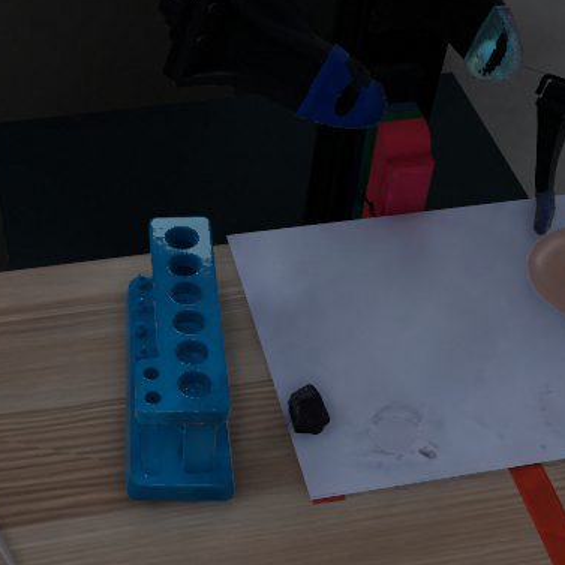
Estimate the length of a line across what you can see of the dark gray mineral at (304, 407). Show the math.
Actual size ≈ 2.8 cm
Edge pixels: (297, 389), (316, 434)
Size in the image = √((316 - 297)² + (434 - 389)²) = 49 px
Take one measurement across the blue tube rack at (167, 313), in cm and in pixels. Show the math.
Actual size ≈ 16.7 cm
Edge pixels: (180, 217), (180, 500)
Size in the image = 500 - 217 = 283 px
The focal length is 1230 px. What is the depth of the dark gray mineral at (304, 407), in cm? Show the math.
Distance from the camera = focal length · actual size / size in the image = 1230 · 2.8 / 49 = 70.3 cm
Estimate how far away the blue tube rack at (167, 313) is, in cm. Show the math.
Distance from the camera = focal length · actual size / size in the image = 1230 · 16.7 / 283 = 72.6 cm
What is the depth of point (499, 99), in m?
2.152
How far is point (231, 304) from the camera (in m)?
0.774
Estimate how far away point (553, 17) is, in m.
2.322
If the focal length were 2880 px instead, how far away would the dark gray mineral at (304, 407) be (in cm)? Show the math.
Distance from the camera = focal length · actual size / size in the image = 2880 · 2.8 / 49 = 164.6 cm
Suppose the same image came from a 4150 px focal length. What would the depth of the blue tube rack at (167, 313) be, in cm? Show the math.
Distance from the camera = focal length · actual size / size in the image = 4150 · 16.7 / 283 = 244.9 cm
